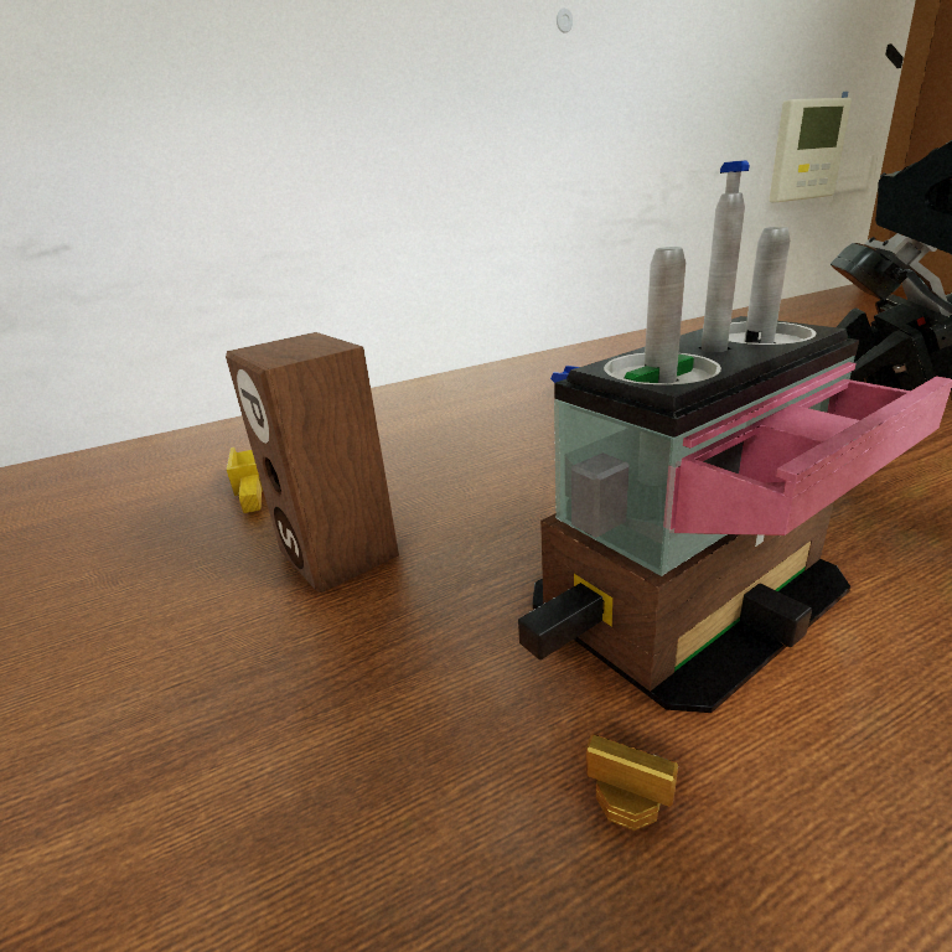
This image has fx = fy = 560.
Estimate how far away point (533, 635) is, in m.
0.216
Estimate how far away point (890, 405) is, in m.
0.197
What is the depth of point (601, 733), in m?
0.217
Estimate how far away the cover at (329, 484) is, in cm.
30.3
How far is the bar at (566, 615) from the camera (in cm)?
22.9
